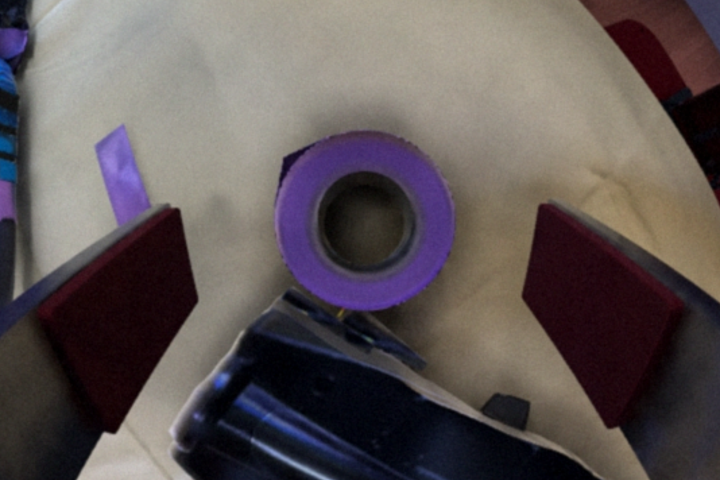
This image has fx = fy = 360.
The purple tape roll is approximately 4 centimetres in width.
